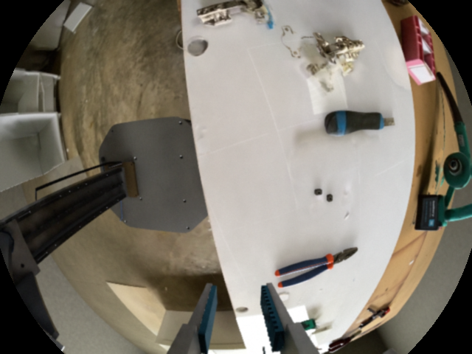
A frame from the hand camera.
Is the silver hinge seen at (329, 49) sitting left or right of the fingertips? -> right
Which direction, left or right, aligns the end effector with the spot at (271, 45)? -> right
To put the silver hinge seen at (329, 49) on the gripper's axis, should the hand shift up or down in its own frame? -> up
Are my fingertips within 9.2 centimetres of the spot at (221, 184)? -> no
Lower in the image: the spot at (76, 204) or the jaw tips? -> the jaw tips
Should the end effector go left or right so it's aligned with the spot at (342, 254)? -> right
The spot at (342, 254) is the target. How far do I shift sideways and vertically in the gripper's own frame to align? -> right by 23.2 centimetres and down by 6.6 centimetres
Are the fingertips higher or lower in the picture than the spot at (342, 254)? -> lower
